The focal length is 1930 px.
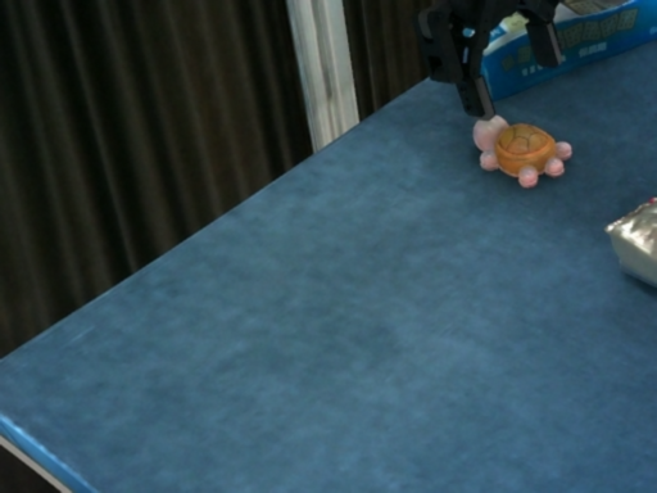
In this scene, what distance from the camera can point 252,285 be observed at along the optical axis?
1.48 m

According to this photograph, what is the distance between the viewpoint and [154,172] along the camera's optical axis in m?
1.61

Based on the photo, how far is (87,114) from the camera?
1528mm

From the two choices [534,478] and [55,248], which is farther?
[55,248]

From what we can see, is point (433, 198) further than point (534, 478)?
Yes

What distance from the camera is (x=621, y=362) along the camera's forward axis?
1360mm

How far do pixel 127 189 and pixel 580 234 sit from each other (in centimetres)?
37.5

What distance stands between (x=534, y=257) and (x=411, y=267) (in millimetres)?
94

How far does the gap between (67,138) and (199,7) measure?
0.516ft

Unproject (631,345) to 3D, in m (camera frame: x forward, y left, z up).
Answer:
(1.371, -0.216, -0.071)

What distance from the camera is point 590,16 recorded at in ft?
5.30

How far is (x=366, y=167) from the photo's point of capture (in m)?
1.57

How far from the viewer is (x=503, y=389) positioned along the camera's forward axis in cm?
135.5

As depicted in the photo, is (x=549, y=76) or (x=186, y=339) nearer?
(x=186, y=339)

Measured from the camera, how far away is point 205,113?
1.63 metres

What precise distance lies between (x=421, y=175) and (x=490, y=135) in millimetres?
64

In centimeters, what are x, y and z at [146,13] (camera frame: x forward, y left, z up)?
(153.1, 14.4, 18.5)
